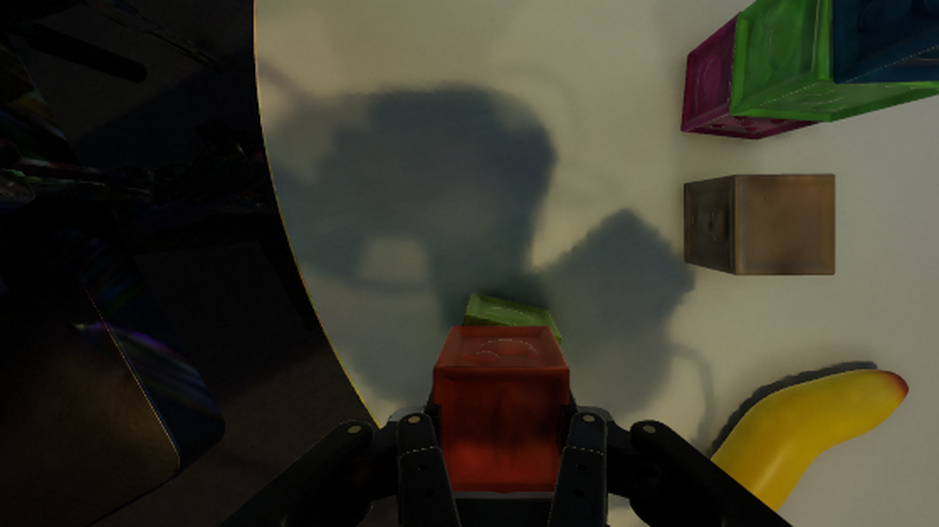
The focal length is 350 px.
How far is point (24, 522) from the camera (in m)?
0.222
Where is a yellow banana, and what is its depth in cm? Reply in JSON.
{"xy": [869, 398], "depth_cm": 20.9}
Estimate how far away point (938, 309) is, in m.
0.239
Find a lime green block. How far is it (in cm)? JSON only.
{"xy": [482, 307], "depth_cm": 21.7}
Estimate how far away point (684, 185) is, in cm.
23.7
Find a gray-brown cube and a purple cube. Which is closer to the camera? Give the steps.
Gray-brown cube: pixel (783, 229), depth: about 18.7 cm
Purple cube: pixel (704, 96), depth: about 21.6 cm
Depths: 18.7 < 21.6
Closer to the camera: gray-brown cube
